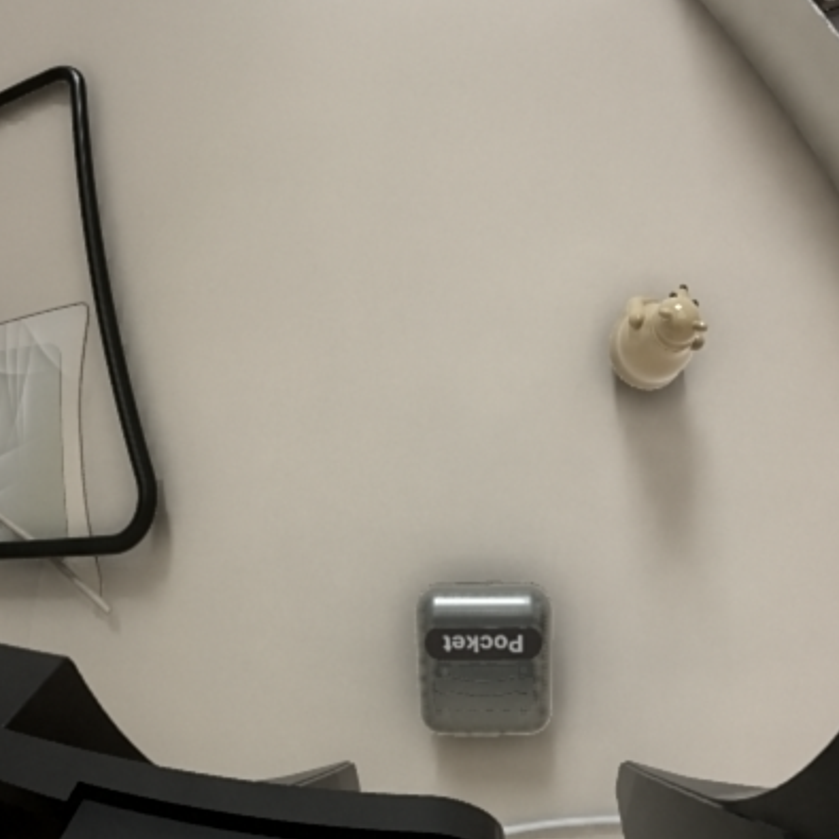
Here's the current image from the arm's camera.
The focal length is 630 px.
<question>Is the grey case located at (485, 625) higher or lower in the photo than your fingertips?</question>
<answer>higher</answer>
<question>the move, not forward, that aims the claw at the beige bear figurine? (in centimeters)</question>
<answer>right 4.6 cm, up 9.8 cm</answer>
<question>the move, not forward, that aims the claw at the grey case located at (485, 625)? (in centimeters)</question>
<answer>left 0.1 cm, up 2.0 cm</answer>
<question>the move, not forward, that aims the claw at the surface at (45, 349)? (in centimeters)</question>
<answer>left 16.6 cm, up 9.3 cm</answer>
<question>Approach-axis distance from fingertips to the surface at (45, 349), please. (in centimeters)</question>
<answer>about 8.9 cm</answer>
